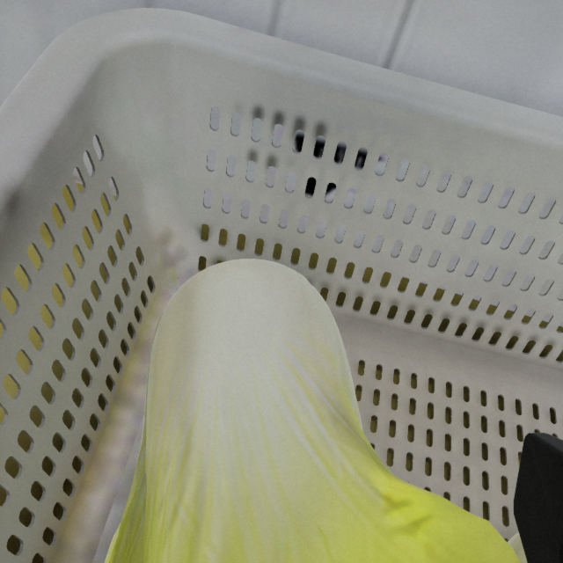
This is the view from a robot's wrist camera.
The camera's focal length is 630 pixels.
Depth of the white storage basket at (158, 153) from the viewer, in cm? 22.4cm.
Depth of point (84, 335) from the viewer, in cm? 20.1cm.
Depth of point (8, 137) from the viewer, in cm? 16.2cm.
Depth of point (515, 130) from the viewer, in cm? 20.1cm.
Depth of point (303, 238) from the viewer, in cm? 24.3cm.
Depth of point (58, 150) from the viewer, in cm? 17.3cm.
